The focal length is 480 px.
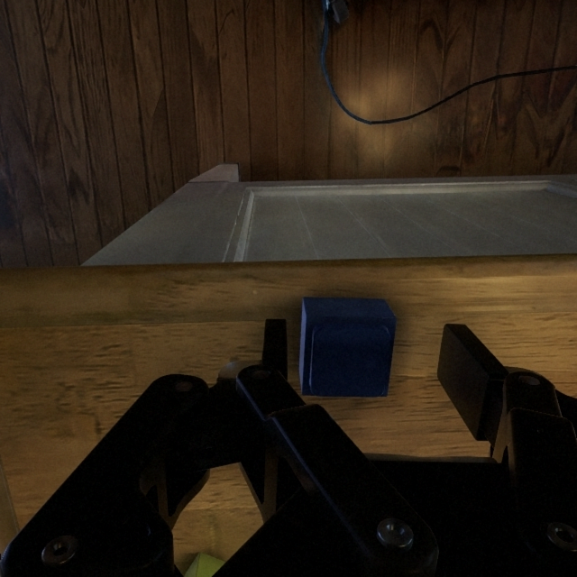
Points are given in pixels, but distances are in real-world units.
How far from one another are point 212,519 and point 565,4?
116.3 centimetres

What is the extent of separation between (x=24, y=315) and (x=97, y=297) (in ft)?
0.096

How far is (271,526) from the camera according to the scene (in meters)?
0.080

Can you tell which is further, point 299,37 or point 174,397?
point 299,37

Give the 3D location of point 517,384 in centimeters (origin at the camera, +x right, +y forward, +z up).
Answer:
(5.7, 12.1, -2.4)

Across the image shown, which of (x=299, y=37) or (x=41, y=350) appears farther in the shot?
(x=299, y=37)

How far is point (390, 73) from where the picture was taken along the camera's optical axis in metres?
0.998

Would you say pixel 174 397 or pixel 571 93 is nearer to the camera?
pixel 174 397

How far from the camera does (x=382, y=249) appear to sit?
36.0cm

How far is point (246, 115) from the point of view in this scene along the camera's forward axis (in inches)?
40.03

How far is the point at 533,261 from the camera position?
0.193 meters

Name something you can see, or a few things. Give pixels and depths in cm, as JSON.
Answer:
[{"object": "blue toy block", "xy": [338, 352], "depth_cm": 16.6}]

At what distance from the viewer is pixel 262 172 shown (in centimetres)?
105.6

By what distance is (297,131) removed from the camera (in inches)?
40.55

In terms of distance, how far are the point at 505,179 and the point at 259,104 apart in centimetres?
56.2

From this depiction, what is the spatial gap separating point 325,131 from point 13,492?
3.101 ft

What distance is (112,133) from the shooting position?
1.021 m

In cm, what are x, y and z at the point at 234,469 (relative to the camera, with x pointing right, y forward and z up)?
(-2.3, 21.0, -7.9)
